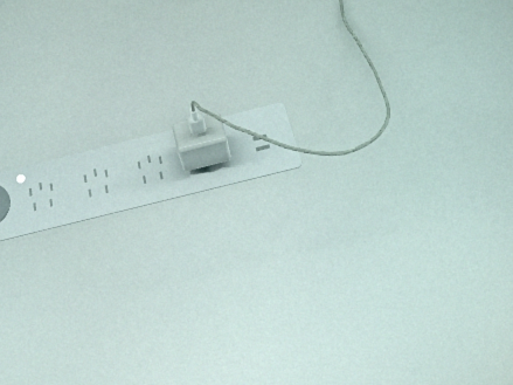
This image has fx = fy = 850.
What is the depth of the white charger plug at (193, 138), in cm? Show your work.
Physical size ≈ 3.5 cm
Endpoints: (175, 143), (224, 130)
Apparent size = √((224 − 175)² + (143 − 130)²) = 51 px
Depth = focal length × physical size / apparent size = 850 × 3.5 / 51 = 58.3 cm
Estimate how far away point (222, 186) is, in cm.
61.5
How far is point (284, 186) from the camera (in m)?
0.606
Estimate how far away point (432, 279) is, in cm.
55.5
